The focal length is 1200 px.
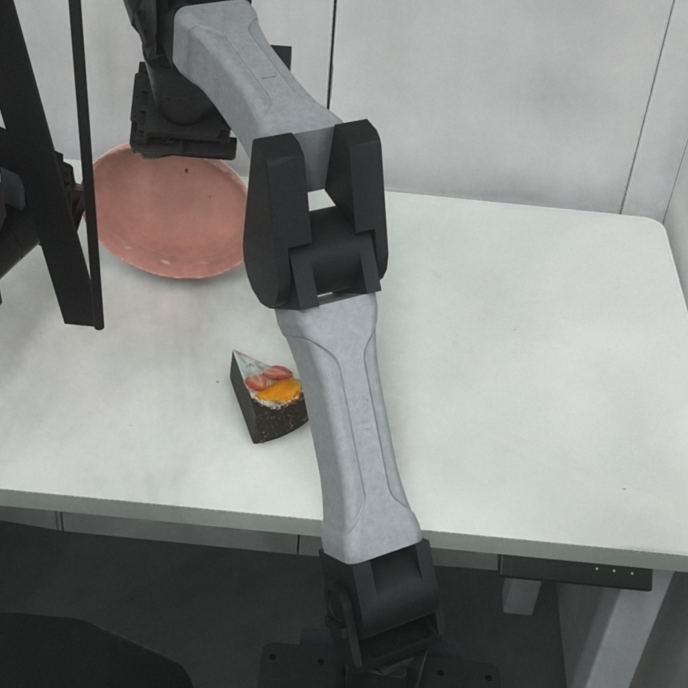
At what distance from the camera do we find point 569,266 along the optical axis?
4.927 ft

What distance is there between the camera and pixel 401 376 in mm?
1312

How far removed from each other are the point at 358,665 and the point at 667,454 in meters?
0.491

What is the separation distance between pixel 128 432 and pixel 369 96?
1.861 feet

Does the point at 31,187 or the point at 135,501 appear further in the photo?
the point at 135,501

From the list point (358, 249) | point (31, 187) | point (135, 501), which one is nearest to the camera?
point (31, 187)

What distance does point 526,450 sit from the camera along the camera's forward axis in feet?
4.061

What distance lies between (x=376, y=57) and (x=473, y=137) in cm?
16.9

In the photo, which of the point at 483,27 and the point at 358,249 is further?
the point at 483,27

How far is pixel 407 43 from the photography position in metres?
1.477

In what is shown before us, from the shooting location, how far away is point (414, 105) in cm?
152.9

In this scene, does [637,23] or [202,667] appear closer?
[637,23]

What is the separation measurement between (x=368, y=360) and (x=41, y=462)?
1.432 ft

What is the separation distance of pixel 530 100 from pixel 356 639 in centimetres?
84.8

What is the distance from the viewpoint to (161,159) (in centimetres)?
128.6

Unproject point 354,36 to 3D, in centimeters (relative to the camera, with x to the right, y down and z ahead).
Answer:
(1.3, -37.7, 147.2)

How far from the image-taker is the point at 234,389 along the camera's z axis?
127.1 cm

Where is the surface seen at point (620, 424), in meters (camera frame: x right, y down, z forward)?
(0.296, 0.086, 1.280)

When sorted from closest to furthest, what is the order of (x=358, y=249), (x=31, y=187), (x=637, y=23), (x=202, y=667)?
(x=31, y=187)
(x=358, y=249)
(x=637, y=23)
(x=202, y=667)

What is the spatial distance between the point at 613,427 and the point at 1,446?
0.632 metres

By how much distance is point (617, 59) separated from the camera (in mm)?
1485

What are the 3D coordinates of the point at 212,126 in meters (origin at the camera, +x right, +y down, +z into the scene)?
(-0.124, -0.204, 1.130)

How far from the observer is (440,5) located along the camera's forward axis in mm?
1445
